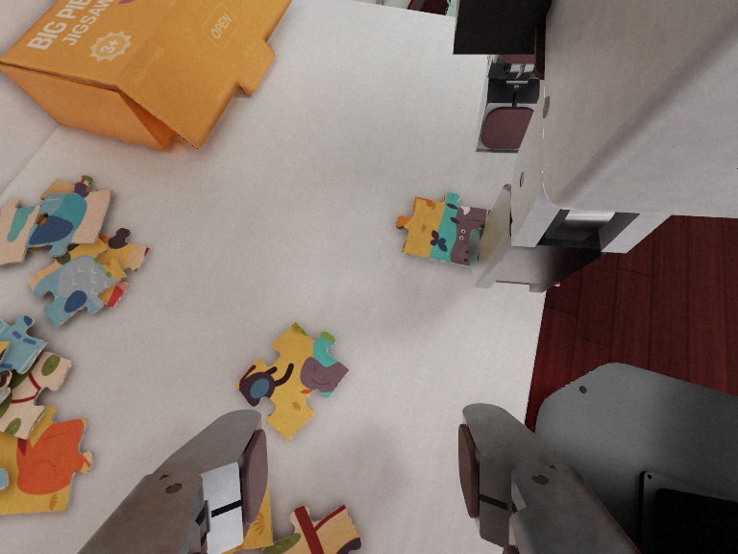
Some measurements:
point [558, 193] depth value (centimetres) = 7.8
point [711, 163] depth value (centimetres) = 5.7
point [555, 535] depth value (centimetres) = 9.7
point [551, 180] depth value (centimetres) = 8.3
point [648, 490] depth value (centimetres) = 59.4
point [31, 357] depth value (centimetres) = 25.4
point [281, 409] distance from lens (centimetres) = 24.0
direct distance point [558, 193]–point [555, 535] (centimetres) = 8.8
